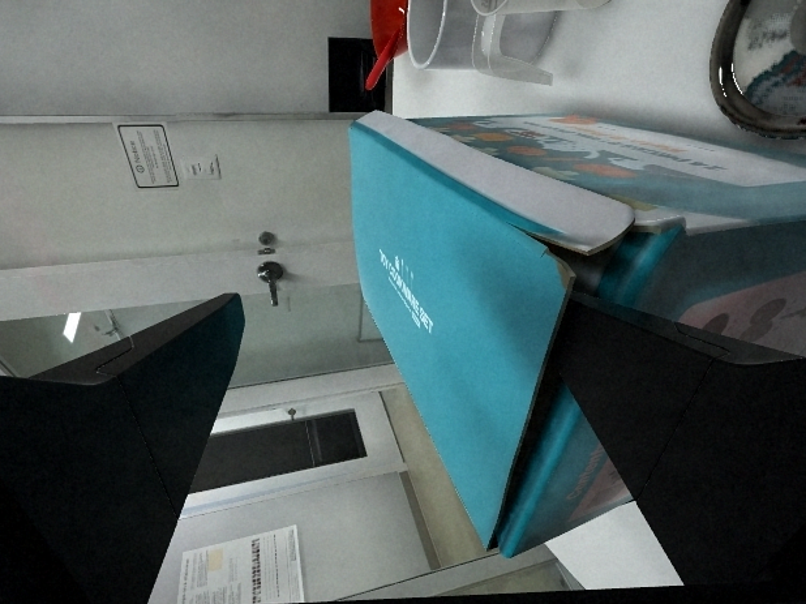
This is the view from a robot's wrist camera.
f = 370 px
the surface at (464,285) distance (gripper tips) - 4.2 cm.
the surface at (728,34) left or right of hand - Right.
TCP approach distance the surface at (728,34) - 13.2 cm.
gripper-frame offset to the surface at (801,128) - Right by 19.3 cm / up by 4.3 cm / forward by 8.3 cm.
